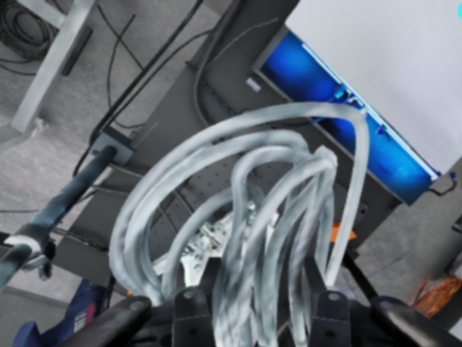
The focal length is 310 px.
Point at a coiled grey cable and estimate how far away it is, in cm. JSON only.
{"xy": [159, 182], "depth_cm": 13.4}
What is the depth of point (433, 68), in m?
0.498
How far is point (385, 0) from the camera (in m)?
0.445
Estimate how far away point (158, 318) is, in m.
0.114
